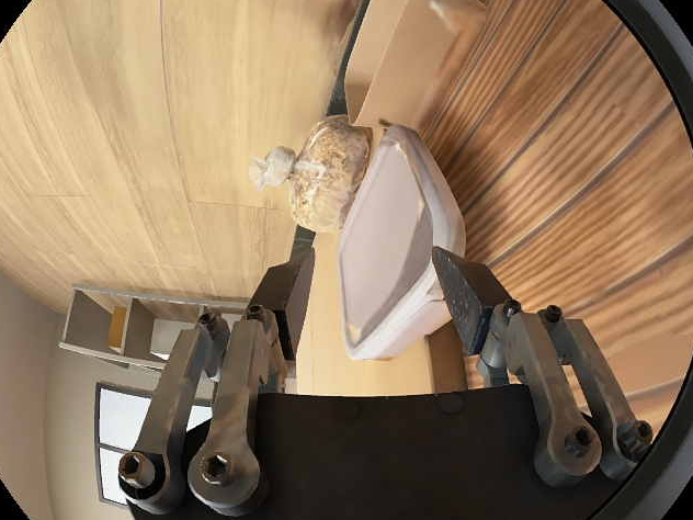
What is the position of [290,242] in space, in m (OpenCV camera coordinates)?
(-0.210, -0.063, 1.032)

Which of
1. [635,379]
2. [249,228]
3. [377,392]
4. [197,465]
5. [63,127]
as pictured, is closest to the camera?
[197,465]

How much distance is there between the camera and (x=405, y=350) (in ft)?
0.963

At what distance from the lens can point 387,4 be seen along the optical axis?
31.8 cm

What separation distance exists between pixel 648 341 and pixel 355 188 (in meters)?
0.436

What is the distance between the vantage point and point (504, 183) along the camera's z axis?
219 mm

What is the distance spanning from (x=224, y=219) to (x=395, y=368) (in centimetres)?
78.1

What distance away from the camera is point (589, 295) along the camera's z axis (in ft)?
0.441

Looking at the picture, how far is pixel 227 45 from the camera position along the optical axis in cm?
39.1

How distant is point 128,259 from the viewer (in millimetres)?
1060

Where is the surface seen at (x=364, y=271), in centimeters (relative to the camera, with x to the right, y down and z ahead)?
(2.2, 1.4, 34.2)

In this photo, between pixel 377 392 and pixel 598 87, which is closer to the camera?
pixel 598 87

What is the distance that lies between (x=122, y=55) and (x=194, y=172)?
38.9 cm

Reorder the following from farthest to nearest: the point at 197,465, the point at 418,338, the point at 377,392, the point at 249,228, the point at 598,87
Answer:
the point at 249,228 > the point at 377,392 > the point at 418,338 > the point at 598,87 > the point at 197,465

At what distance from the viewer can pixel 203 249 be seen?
1034 mm

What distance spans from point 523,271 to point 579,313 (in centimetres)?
6.2

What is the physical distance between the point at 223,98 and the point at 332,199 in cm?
34.7

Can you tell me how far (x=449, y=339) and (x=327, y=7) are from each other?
543 mm

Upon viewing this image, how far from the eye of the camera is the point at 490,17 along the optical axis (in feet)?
0.669

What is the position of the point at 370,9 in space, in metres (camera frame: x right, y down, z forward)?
(0.039, -0.407, 0.328)

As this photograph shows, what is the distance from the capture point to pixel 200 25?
34.0 cm

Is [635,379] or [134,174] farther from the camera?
[134,174]
